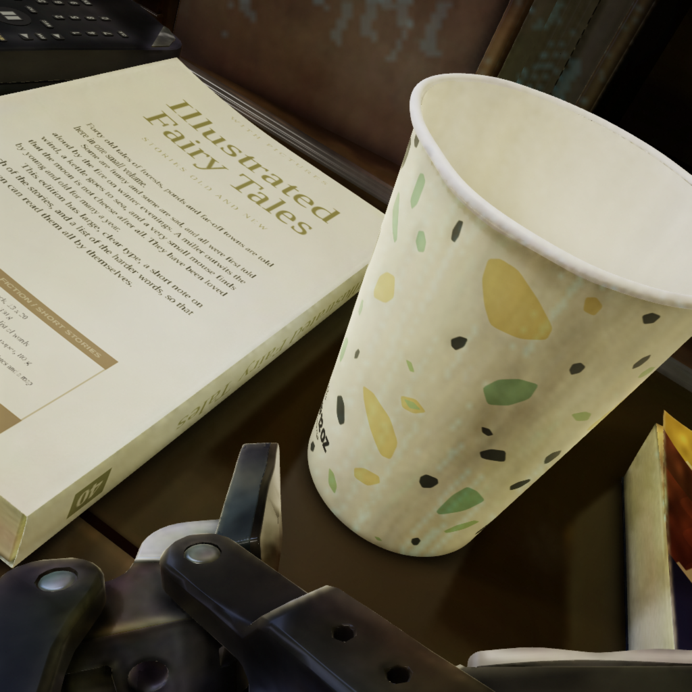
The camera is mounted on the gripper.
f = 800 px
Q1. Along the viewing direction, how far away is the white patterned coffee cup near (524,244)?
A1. 15.1 cm

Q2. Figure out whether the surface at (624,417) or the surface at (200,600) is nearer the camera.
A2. the surface at (200,600)

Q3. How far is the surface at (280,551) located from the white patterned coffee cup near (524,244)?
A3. 7.4 cm

